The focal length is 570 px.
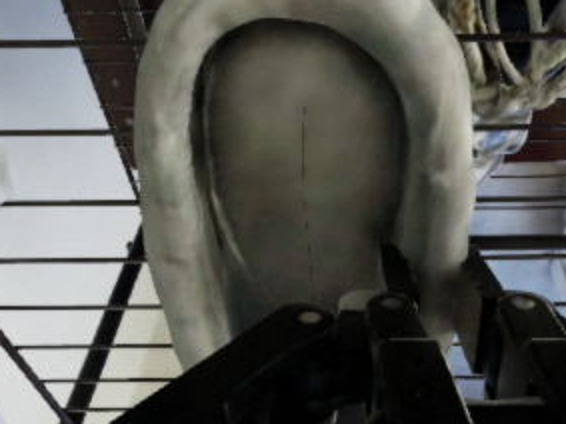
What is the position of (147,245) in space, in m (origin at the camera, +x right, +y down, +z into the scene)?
(-0.037, 0.010, 0.169)

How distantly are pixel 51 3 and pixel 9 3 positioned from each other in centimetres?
11.6

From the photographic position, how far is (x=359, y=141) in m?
0.148

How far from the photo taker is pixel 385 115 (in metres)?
0.142

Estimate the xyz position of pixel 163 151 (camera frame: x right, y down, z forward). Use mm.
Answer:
(-27, -14, 145)

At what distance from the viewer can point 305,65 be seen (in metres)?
0.139

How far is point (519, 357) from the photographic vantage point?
0.102m

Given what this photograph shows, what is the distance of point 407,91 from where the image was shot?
0.412ft

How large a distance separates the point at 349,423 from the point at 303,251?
116 mm

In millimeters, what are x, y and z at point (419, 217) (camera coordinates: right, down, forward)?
(35, 2, 142)

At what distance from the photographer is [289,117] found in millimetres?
148

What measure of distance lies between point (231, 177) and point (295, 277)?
1.92 inches

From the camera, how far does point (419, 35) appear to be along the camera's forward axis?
12.1 centimetres

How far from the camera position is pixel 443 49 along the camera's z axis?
0.402 ft

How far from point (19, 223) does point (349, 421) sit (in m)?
0.742

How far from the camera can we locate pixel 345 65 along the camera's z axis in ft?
0.447
